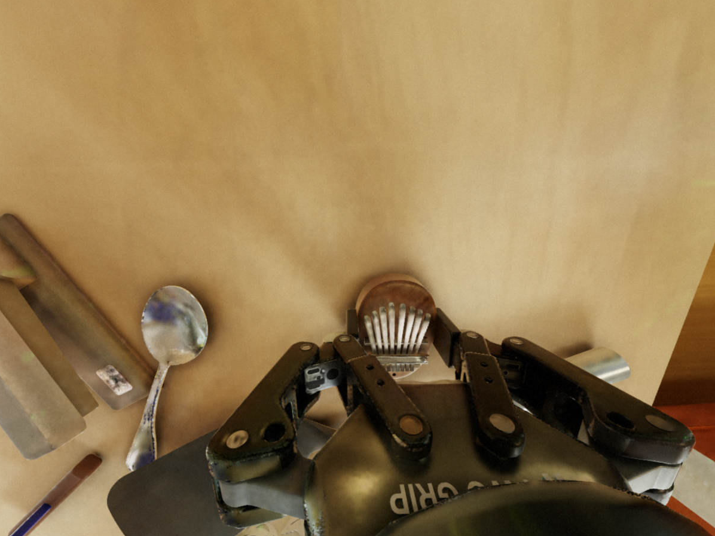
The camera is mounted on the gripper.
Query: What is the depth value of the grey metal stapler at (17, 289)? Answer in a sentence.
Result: From the lens, the grey metal stapler at (17, 289) is about 5.5 inches away.
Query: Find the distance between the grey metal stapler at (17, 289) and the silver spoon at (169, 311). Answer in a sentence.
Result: The direct distance between the grey metal stapler at (17, 289) and the silver spoon at (169, 311) works out to 3.1 inches.
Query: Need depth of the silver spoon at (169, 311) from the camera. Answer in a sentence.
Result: The camera is separated from the silver spoon at (169, 311) by 6.2 inches.
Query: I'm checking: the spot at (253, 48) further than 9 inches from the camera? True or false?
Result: False
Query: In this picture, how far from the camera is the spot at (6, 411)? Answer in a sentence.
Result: The z-distance from the camera to the spot at (6, 411) is 4.8 inches.
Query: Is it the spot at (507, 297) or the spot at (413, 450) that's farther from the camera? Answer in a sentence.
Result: Comparing the spot at (507, 297) with the spot at (413, 450), the object at greater depth is the spot at (507, 297).
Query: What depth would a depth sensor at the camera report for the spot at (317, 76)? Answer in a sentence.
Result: The spot at (317, 76) lies at roughly 5.2 inches from the camera.
